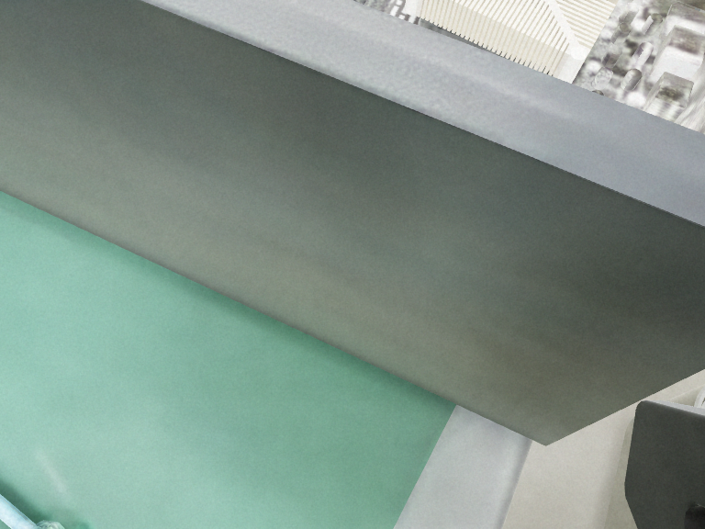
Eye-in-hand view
jaw alignment to the point at (x=471, y=16) - 6.9 cm to the right and 5.9 cm up
jaw alignment to the point at (x=258, y=16) - 0.8 cm to the left and 5.6 cm up
forward distance from fingertips along the gripper's axis to the point at (x=471, y=16) - 23.2 cm
lateral move to align with the point at (x=157, y=259) - 6.1 cm to the left
TCP approach distance the point at (x=157, y=259) - 21.3 cm
